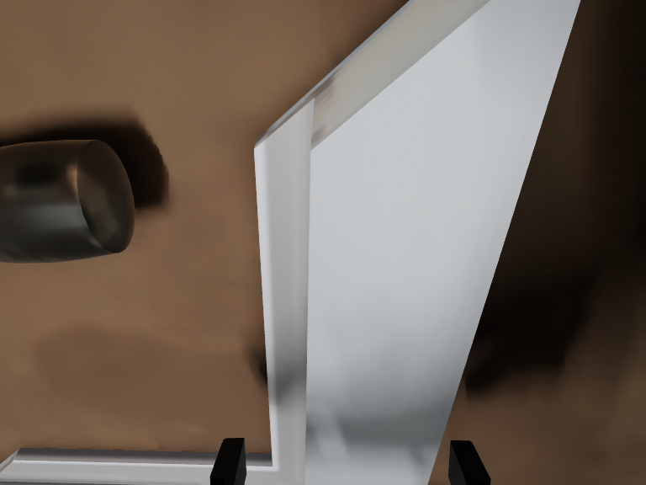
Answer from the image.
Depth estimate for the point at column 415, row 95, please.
8.9 centimeters
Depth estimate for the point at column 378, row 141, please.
9.4 centimeters
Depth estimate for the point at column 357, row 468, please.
16.6 centimeters
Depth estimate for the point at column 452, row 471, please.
17.0 centimeters
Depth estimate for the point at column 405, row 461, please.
16.3 centimeters
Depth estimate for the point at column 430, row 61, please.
8.5 centimeters
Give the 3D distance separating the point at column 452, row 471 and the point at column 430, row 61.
14.1 centimeters
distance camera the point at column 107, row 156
12.4 centimeters
